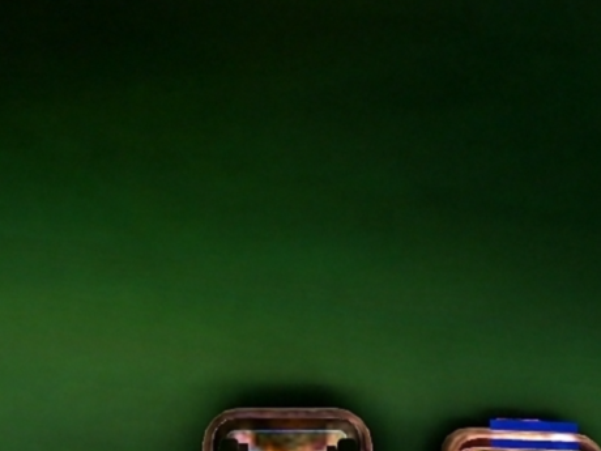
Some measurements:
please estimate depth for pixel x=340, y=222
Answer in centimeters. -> Roughly 14.5 cm from the viewpoint.
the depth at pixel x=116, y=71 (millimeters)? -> Depth: 155 mm.
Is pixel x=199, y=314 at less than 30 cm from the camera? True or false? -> True
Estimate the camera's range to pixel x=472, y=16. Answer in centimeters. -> It's 16.5 cm away.
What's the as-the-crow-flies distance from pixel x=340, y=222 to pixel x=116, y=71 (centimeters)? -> Around 8.5 cm.
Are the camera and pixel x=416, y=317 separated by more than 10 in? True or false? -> False
